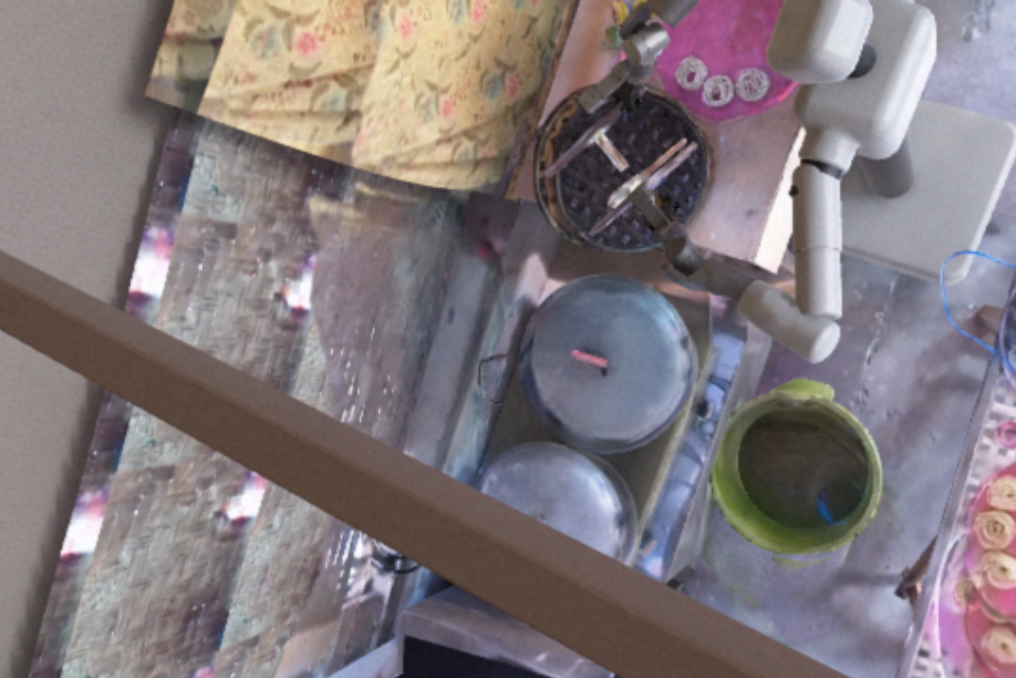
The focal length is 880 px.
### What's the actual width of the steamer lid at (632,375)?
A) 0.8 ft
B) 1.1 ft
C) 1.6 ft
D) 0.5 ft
C)

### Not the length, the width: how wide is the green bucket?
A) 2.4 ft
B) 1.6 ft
B)

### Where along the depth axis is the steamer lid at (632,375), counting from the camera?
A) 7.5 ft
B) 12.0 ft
A)

